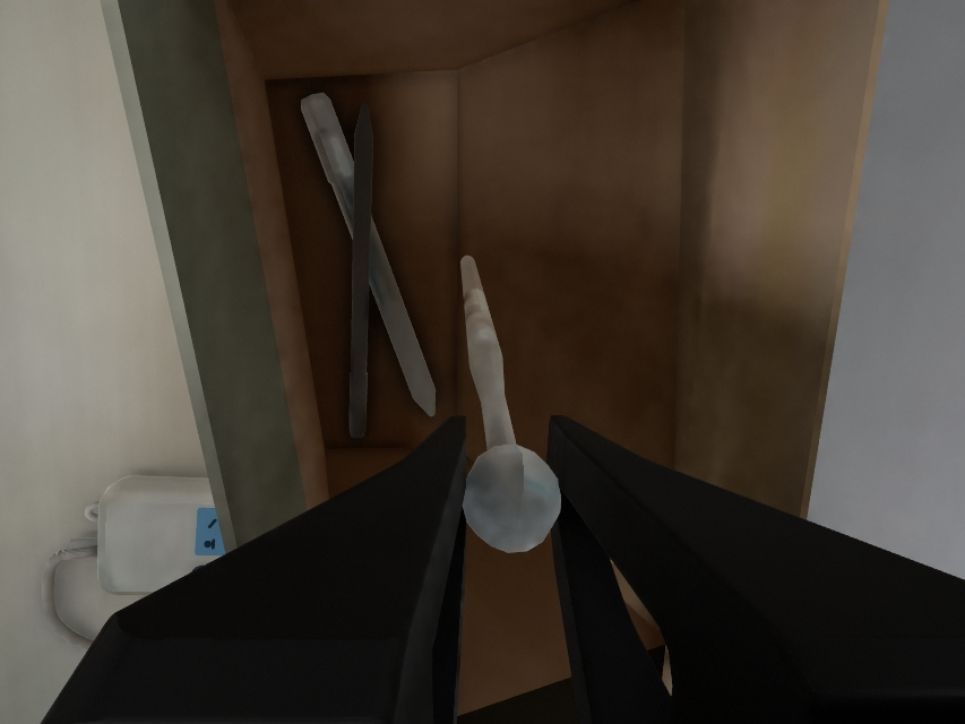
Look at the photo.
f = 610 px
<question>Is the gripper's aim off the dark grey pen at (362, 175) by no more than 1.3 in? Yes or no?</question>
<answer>No.</answer>
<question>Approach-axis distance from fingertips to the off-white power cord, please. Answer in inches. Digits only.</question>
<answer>7.0</answer>
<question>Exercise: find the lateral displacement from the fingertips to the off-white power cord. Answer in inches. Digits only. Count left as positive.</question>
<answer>10.3</answer>
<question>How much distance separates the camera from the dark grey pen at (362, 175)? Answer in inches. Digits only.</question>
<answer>12.8</answer>
